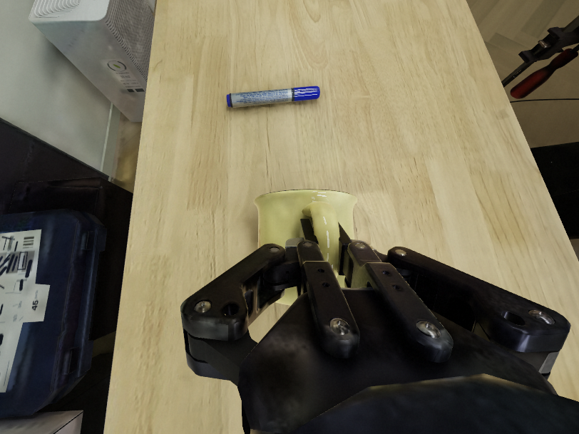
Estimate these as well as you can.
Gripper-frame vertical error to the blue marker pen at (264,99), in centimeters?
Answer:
11.1 centimeters up
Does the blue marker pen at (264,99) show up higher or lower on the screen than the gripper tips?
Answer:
higher
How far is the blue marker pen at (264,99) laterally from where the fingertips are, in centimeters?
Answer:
4.6 centimeters left
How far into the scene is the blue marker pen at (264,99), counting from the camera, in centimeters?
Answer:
31.1 centimeters
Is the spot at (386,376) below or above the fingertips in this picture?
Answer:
below
